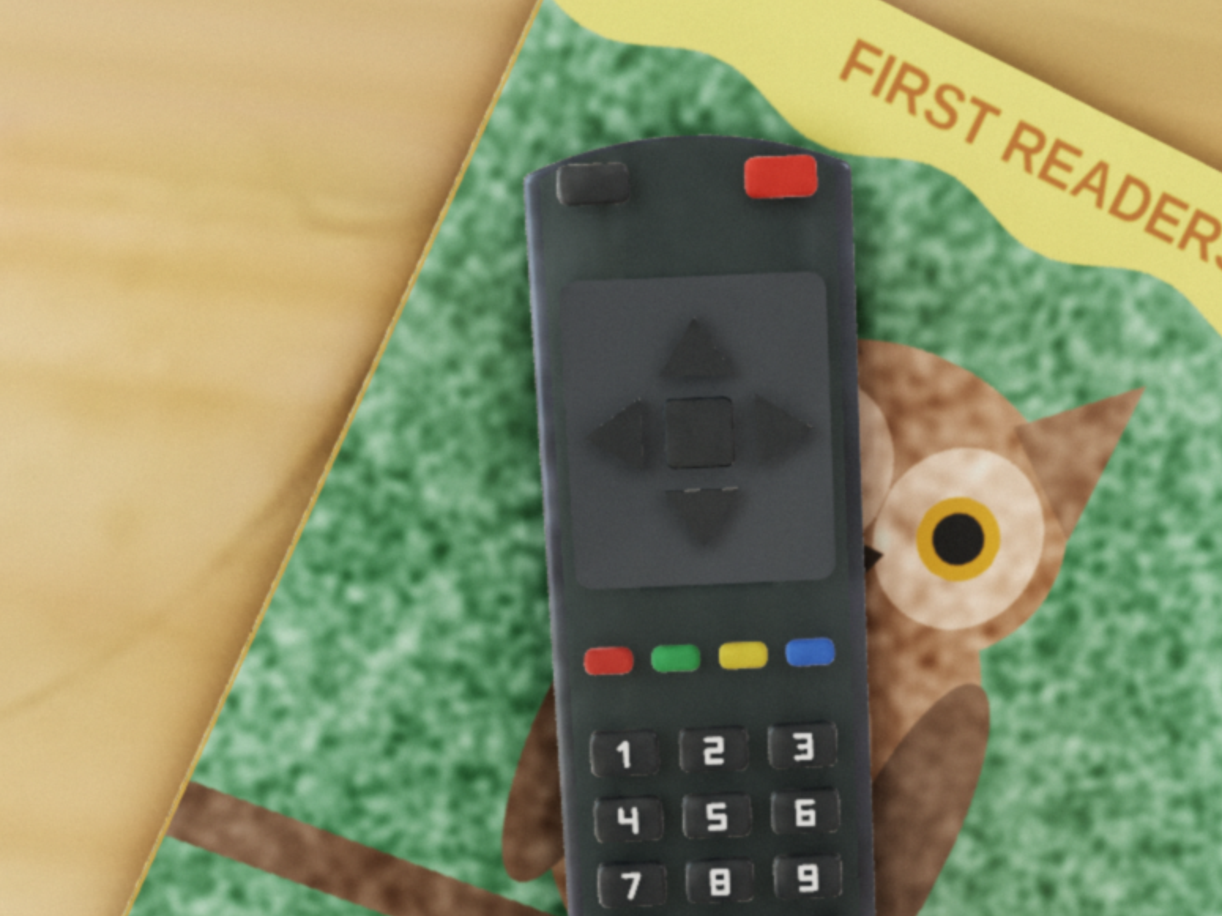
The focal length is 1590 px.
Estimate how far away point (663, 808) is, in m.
0.19
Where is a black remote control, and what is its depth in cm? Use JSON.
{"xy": [694, 915], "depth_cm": 18.9}
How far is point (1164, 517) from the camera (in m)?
0.20
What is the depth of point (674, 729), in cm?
18.5
